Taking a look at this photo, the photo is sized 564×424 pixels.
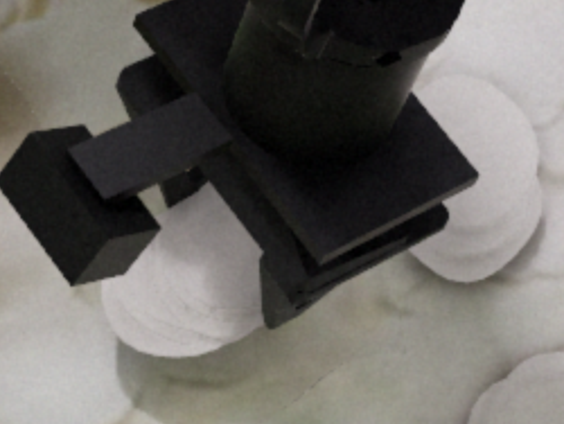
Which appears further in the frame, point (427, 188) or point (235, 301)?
point (235, 301)

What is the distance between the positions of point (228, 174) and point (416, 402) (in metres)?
0.15

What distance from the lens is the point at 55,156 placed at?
66.7cm

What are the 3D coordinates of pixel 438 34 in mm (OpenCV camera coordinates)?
(46, -52, 659)

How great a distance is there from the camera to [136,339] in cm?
78.7

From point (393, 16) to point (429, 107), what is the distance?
20.4 centimetres

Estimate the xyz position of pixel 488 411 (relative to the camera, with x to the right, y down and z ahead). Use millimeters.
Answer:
(76, 73, 821)

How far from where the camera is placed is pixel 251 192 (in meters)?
0.71

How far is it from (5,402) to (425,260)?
16.3cm

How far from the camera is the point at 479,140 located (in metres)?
0.85

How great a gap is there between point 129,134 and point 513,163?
221mm

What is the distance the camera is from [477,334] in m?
0.84

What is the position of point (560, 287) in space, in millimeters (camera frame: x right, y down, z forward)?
(105, 29, 848)

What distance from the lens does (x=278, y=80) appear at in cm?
67.7

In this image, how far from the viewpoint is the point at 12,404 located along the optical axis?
0.81 meters

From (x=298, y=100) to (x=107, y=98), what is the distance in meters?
0.21

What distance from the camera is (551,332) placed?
84.2 centimetres

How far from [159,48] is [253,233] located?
0.216ft

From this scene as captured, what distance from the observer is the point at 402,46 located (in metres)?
0.65

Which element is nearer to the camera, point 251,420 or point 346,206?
point 346,206
